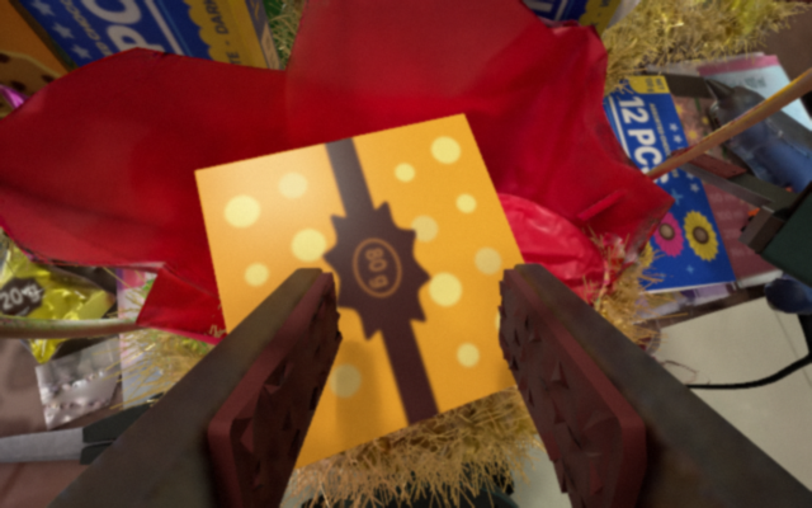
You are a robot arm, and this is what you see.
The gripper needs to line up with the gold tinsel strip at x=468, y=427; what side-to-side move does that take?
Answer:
Probably 0.028 meters right.
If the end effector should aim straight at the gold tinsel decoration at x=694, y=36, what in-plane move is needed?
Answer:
Roughly 0.240 meters right and 0.123 meters up.
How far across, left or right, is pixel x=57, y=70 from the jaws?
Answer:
It comes to 0.190 meters left.
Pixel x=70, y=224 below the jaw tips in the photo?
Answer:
No.
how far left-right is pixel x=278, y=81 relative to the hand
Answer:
Around 0.052 meters left.
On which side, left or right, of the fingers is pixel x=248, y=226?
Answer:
Left, judging by the image.
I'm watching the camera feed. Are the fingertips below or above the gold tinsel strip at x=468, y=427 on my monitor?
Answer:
The fingertips appear above the gold tinsel strip at x=468, y=427 in the frame.
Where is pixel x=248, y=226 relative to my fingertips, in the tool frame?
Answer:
Move the gripper 0.047 meters left, 0.010 meters up and 0.028 meters forward.
